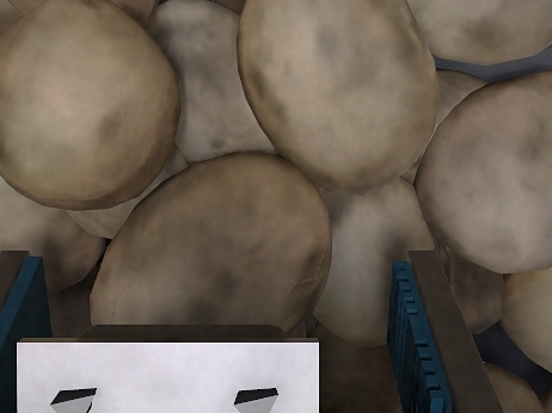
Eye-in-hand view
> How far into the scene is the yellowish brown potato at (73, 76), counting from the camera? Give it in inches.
It's 6.5in away.
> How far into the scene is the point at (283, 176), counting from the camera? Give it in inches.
It's 7.5in away.
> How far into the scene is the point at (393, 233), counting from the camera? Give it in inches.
It's 8.5in away.
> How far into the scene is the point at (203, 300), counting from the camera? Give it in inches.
It's 7.0in away.
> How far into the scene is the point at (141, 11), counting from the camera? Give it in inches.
It's 7.6in away.
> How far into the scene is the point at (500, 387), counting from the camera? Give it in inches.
It's 9.6in away.
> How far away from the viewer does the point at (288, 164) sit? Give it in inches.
Approximately 7.7in.
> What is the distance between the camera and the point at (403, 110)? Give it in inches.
Maybe 7.2in.
